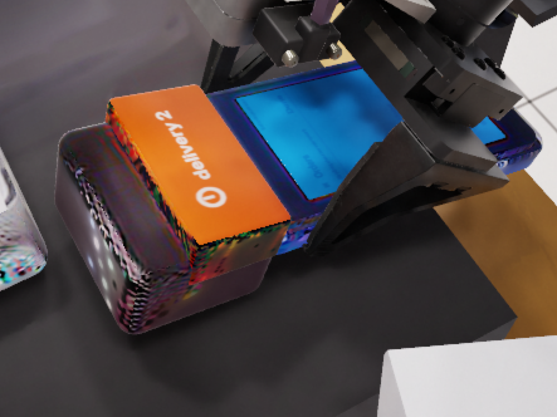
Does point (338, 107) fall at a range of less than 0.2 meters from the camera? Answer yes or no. No.
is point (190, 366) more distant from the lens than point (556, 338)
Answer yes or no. Yes.
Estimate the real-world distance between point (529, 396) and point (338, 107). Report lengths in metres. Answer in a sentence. Between point (529, 396) and point (338, 107), the distance is 0.159 meters.
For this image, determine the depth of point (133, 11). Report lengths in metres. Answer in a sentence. Looking through the camera, point (133, 11) is about 0.452 meters away.
